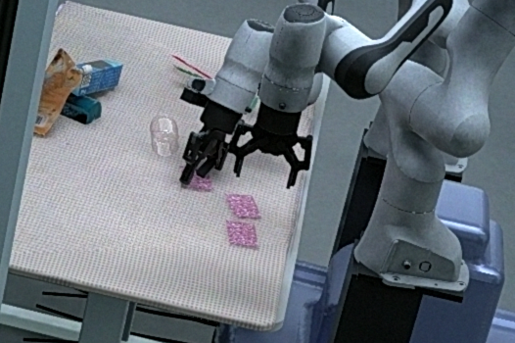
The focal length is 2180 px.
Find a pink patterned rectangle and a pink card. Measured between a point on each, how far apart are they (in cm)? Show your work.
Pink patterned rectangle: pixel (249, 234), depth ≈ 416.8 cm
Pink card: pixel (251, 208), depth ≈ 426.4 cm
Gap across the image ≈ 4.8 cm
Depth gap = 426.4 - 416.8 = 9.6 cm
Distance = √(gap across the image² + depth gap²) = √(4.8² + 9.6²) = 10.7 cm
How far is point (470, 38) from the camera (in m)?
3.971
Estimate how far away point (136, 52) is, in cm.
480.0
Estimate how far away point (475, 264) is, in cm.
434.7
